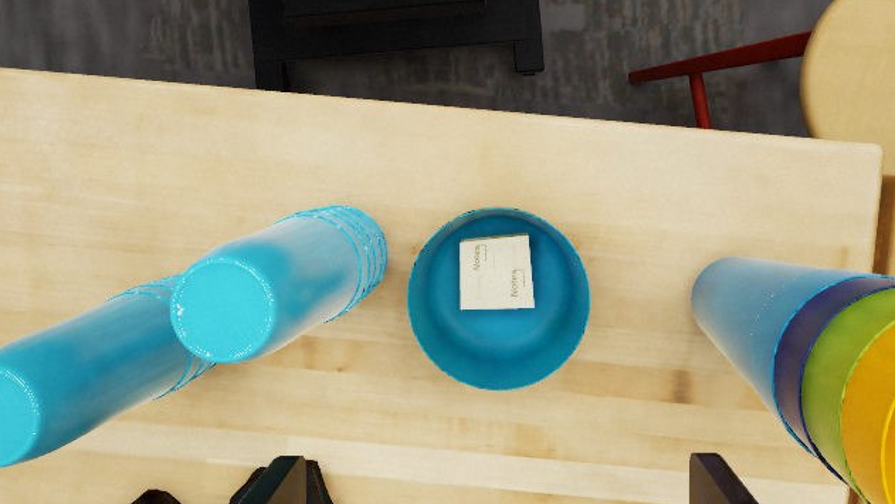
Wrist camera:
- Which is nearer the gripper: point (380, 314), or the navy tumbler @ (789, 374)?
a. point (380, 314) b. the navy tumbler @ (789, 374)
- b. the navy tumbler @ (789, 374)
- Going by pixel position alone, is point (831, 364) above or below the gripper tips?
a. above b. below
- a. above
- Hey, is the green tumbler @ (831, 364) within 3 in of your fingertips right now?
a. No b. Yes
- a. No
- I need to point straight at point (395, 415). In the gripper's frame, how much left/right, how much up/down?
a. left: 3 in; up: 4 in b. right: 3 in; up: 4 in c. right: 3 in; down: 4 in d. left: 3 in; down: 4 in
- d. left: 3 in; down: 4 in
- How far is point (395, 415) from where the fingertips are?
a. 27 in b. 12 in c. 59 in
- b. 12 in
